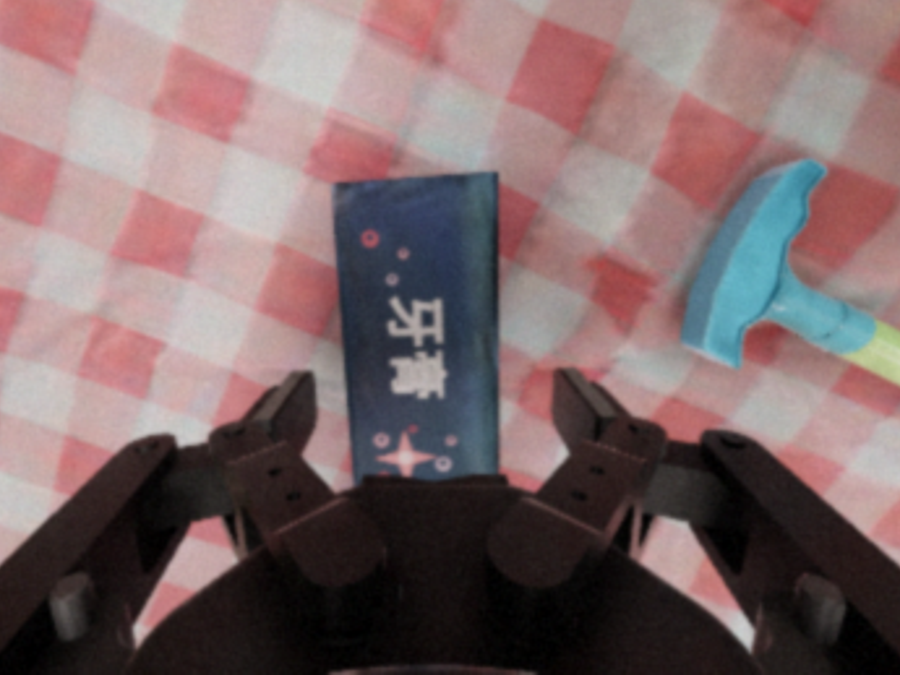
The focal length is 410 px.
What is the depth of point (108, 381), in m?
0.180
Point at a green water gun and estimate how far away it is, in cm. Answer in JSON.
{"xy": [710, 327], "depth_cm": 14.4}
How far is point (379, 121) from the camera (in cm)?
15.4
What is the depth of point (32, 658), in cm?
5.7
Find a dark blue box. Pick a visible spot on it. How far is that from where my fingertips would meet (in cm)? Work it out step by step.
Where the fingertips would meet: pixel (433, 388), depth ≈ 15.4 cm
Dark blue box: pixel (400, 389), depth ≈ 13.7 cm
Forward = object depth - fingertip depth = 13.7 - 15.4 = -1.7 cm
Right of the fingertips ≈ -1.1 cm
Down from the fingertips ≈ -0.3 cm
Distance = sqrt(forward^2 + right^2 + down^2) = sqrt((-1.7)^2 + (-1.1)^2 + (-0.3)^2) = 2.0 cm
